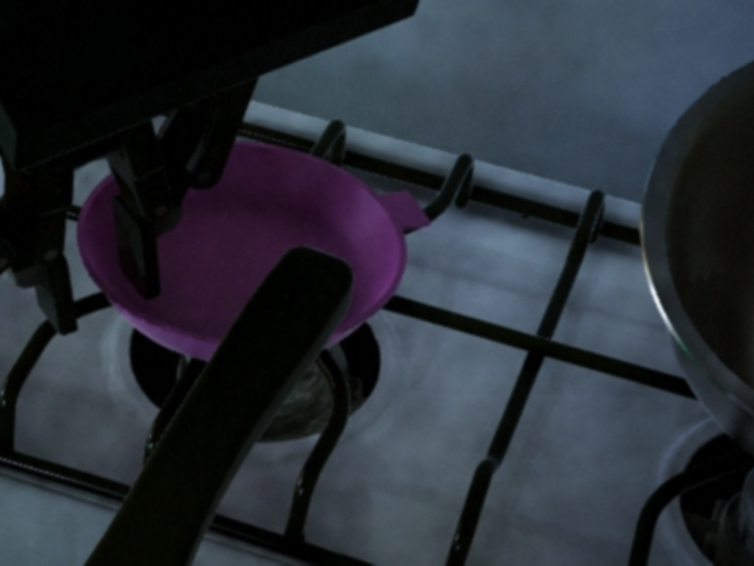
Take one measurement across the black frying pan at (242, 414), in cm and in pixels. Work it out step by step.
Physical size ≈ 2.6 cm
Edge pixels: (187, 395), (258, 440)
Size in pixels = √((258 − 187)² + (440 − 395)²) = 84 px
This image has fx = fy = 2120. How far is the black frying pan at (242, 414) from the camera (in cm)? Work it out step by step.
Distance from the camera = focal length × physical size ÷ size in pixels = 2120 × 2.6 ÷ 84 = 65.6 cm
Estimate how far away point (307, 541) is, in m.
0.798
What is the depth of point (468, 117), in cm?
102.9
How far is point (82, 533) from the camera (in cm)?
76.2
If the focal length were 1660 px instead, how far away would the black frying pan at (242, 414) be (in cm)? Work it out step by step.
Distance from the camera = focal length × physical size ÷ size in pixels = 1660 × 2.6 ÷ 84 = 51.4 cm
